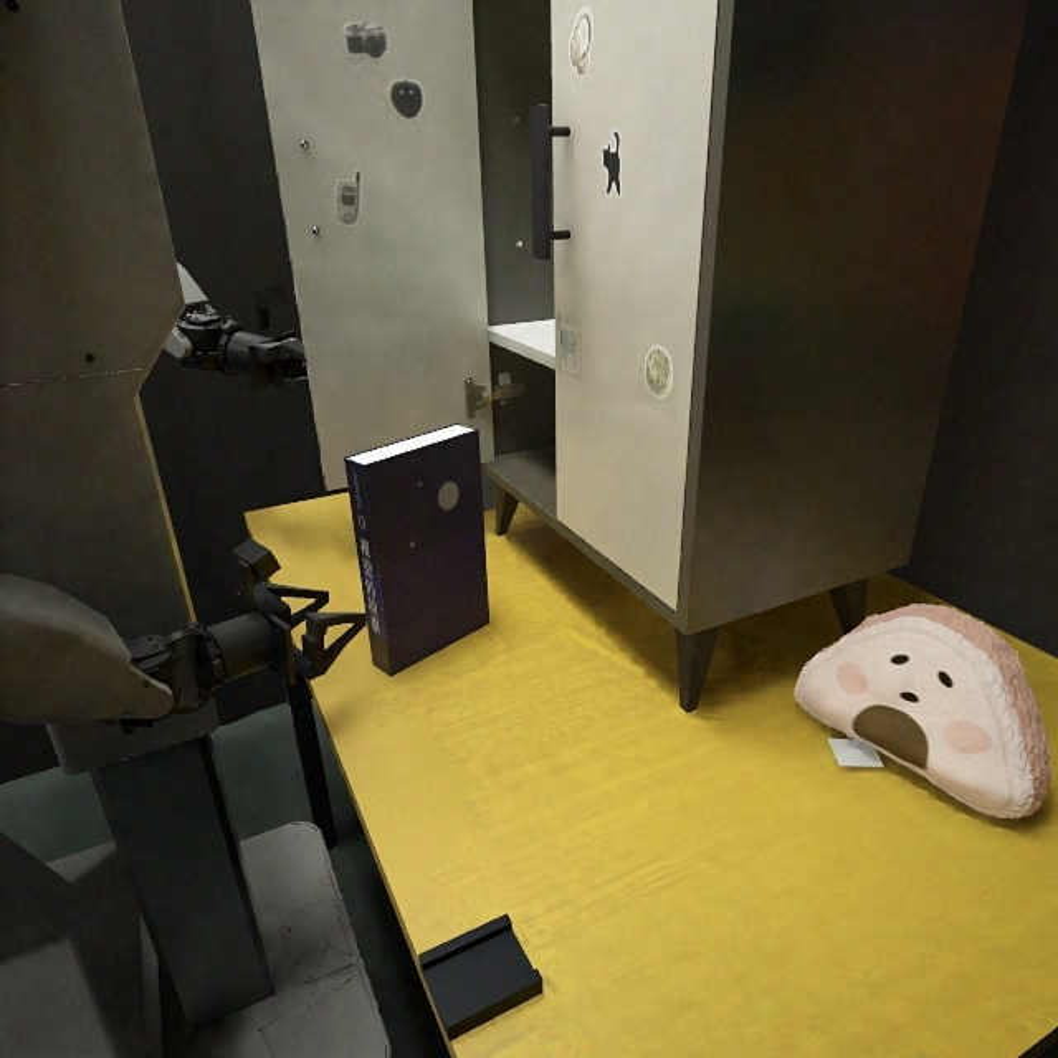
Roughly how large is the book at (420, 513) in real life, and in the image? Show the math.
Actual span: about 27.0 cm
Edge pixels: (410, 436), (439, 649)
Span in the image = sqrt((439 - 410)^2 + (649 - 436)^2) = 215 px
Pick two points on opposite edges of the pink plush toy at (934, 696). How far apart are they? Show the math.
Actual span: about 15.8 cm
Edge pixels: (910, 769), (963, 613)
Span in the image = sqrt((963 - 910)^2 + (769 - 613)^2) = 165 px
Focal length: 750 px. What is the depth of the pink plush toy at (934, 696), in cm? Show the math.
Depth = focal length * actual span / span in the image = 750 * 15.8 / 165 = 71.8 cm
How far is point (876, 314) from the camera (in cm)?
70.0
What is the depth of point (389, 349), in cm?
103.2
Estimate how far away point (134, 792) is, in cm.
85.9
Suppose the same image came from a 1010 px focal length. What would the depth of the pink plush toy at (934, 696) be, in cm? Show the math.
Depth = focal length * actual span / span in the image = 1010 * 15.8 / 165 = 96.7 cm
